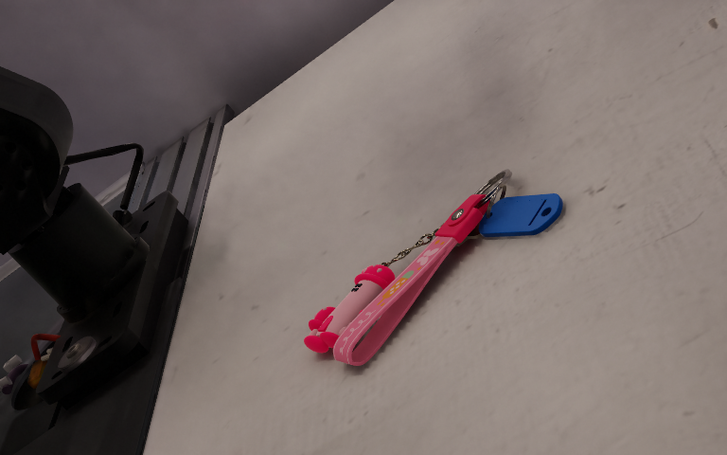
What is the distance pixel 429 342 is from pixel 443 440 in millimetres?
73

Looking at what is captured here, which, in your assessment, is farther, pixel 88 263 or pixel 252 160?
pixel 252 160

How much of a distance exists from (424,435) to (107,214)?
0.379 metres

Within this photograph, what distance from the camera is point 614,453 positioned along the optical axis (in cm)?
42.6

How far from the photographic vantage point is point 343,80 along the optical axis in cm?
94.6

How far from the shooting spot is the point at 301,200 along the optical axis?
80.7 cm

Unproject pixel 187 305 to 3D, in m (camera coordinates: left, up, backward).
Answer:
(0.106, -0.047, -0.795)

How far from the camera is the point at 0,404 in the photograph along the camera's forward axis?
87.4 cm

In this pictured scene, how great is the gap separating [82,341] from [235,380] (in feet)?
0.476

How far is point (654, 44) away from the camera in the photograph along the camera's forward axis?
2.125ft

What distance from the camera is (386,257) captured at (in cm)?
66.1

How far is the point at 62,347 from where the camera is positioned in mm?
804

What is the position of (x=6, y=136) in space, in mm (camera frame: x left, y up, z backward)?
(207, 52, -765)

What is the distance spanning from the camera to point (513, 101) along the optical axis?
27.88 inches

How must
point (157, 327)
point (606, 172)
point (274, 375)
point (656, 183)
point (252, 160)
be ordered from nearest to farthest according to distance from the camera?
point (656, 183), point (606, 172), point (274, 375), point (157, 327), point (252, 160)

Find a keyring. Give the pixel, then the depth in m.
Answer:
(384, 296), 0.598 m

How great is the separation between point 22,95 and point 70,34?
304mm

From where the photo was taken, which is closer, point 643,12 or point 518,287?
point 518,287
